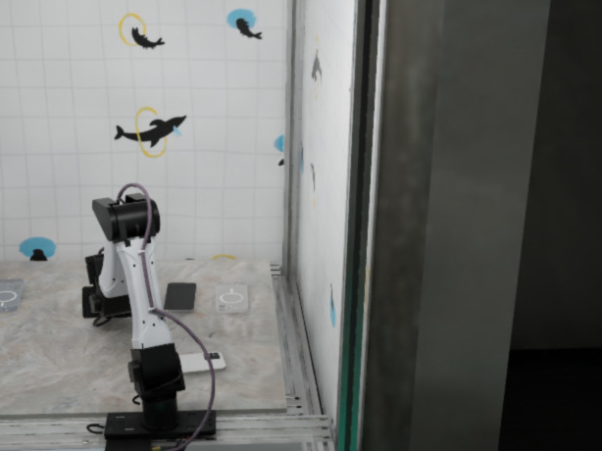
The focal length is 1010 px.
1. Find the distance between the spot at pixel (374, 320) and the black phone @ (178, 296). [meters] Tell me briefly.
Looks like 0.56 meters.
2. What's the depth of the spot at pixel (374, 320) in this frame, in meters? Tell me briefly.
The spot at pixel (374, 320) sits about 2.63 meters away.
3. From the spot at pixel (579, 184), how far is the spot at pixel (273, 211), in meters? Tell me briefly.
About 1.31 meters.
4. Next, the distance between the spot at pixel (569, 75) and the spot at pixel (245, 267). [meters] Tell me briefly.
Close to 1.37 meters.
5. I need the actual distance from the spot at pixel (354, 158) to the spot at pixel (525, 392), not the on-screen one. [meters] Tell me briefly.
Around 2.30 meters, point to point.
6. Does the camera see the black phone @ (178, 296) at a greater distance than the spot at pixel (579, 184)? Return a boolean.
false
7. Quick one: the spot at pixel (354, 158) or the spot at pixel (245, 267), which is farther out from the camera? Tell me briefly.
Farther: the spot at pixel (245, 267)
